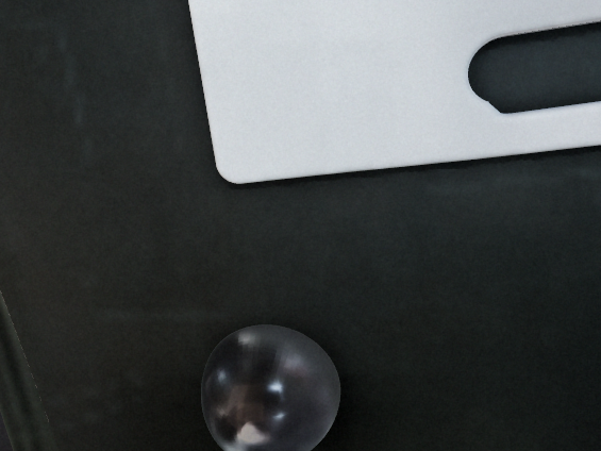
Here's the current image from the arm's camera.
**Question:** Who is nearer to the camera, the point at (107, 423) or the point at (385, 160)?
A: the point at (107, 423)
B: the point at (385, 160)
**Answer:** B

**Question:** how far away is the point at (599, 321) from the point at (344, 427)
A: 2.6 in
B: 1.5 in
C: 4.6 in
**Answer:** C

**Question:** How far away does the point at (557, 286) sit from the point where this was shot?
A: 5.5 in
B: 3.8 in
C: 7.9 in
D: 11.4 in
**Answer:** C

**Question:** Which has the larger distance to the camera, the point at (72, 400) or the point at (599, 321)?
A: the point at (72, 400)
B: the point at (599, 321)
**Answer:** A

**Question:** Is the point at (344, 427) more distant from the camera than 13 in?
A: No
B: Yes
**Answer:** A

